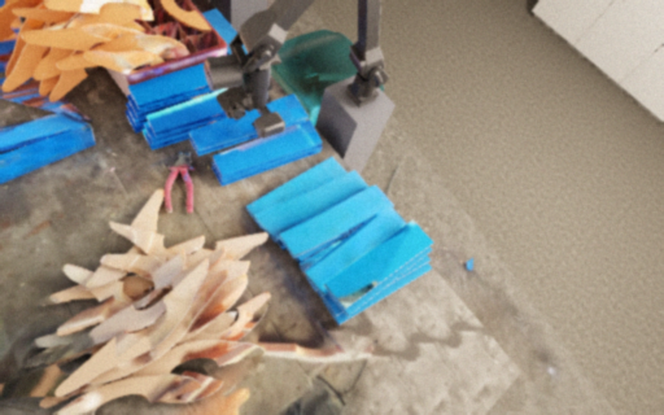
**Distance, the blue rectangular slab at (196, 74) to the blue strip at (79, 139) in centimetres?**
32.3 centimeters

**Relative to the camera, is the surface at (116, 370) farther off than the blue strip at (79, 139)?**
No

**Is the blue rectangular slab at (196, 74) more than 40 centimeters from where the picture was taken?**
Yes

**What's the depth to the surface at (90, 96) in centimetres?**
103.9 centimeters

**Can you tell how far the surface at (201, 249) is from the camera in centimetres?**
87.1 centimeters

